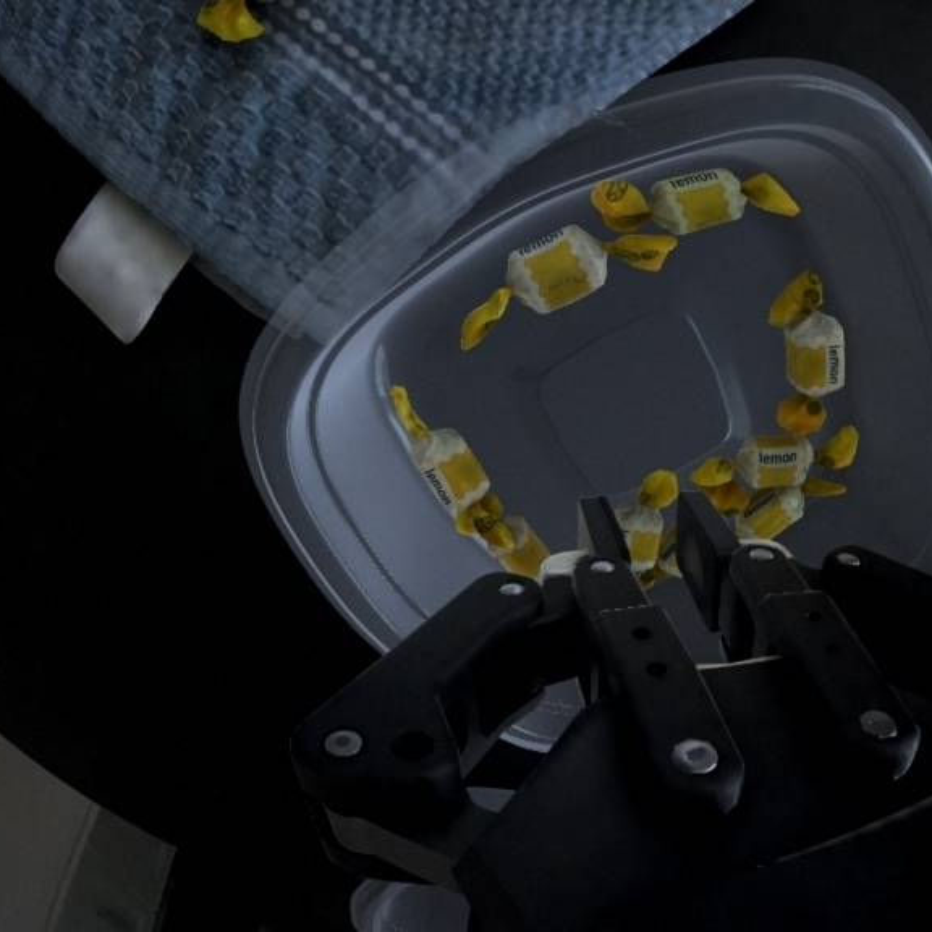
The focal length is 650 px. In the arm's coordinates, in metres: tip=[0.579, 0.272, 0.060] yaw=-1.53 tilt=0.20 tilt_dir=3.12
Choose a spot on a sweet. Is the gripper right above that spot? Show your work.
Sweet: at (769, 455)
Spot straight below the gripper: (622, 466)
Offset right in the image: about 0.043 m
Offset up in the image: about 0.008 m
Image right, in the arm's axes = (cos(yaw), sin(yaw)) = (cos(-1.53), sin(-1.53)) = (0.041, -0.999)
Image up, in the arm's axes = (-sin(yaw), cos(yaw)) = (0.999, 0.041)
Move = offset right * image right + offset up * image up = 0.043 * (0.041, -0.999) + 0.008 * (0.999, 0.041) = (0.010, -0.043) m
Target = tip + move = (0.579, 0.272) + (0.010, -0.043) = (0.589, 0.229) m
Length of the move = sqrt(0.010^2 + (-0.043)^2) = 0.044 m
Lined up (within 0.02 m)? 0.044 >= 0.02, so no
